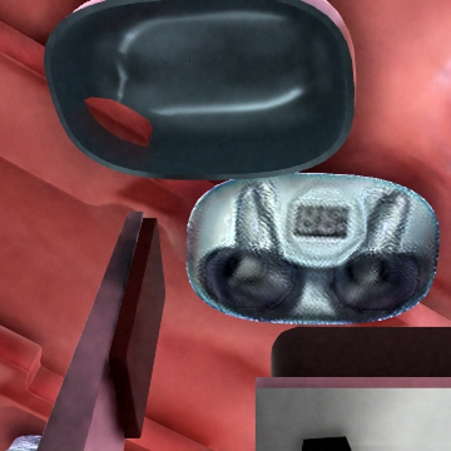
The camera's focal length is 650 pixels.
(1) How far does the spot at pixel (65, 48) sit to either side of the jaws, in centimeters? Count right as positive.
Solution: -5.4
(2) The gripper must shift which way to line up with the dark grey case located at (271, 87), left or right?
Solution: left
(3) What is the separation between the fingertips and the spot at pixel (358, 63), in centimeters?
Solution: 4.4
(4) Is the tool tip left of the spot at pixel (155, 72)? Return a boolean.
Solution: false
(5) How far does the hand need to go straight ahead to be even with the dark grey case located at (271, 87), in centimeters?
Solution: 2.0
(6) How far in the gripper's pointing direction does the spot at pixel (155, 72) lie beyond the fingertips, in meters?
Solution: 0.025
